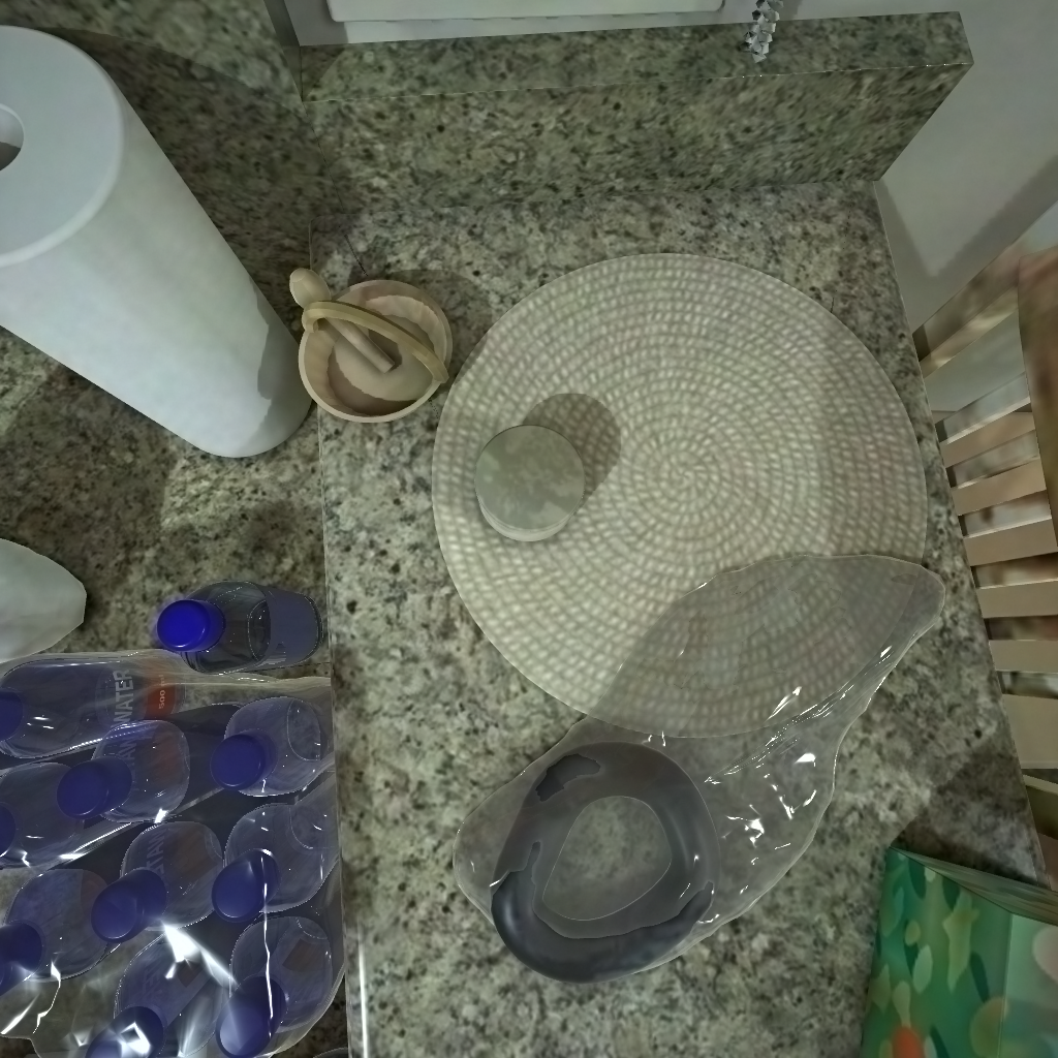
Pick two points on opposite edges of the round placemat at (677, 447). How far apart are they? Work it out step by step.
Real span ≈ 36.6 cm
Opposite edges: (442, 554), (875, 359)
Span in pixels = sqrt((875 - 442)^2 + (554 - 359)^2) = 475 px
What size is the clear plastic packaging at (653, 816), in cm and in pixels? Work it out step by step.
Real span ≈ 36.1 cm
Opposite edges: (517, 958), (900, 560)
Span in pixels = sqrt((900 - 517)^2 + (958 - 560)^2) = 552 px
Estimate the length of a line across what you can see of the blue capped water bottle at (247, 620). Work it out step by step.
Real span ≈ 6.2 cm
Opposite edges: (242, 580), (255, 669)
Span in pixels = sqrt((255 - 242)^2 + (669 - 580)^2) = 90 px
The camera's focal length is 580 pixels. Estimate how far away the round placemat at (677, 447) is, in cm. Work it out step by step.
Distance = focal length * real span / span in pixels = 580 * 36.6 / 475 = 44.7 cm
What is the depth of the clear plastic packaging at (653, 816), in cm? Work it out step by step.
Distance = focal length * real span / span in pixels = 580 * 36.1 / 552 = 37.9 cm
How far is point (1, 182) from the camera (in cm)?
27.2
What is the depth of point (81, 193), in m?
0.27
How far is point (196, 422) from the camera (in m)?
0.45
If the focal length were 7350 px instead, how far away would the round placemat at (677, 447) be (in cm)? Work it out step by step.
Distance = focal length * real span / span in pixels = 7350 * 36.6 / 475 = 566.3 cm
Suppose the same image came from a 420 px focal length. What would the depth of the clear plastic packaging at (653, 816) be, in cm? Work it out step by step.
Distance = focal length * real span / span in pixels = 420 * 36.1 / 552 = 27.5 cm
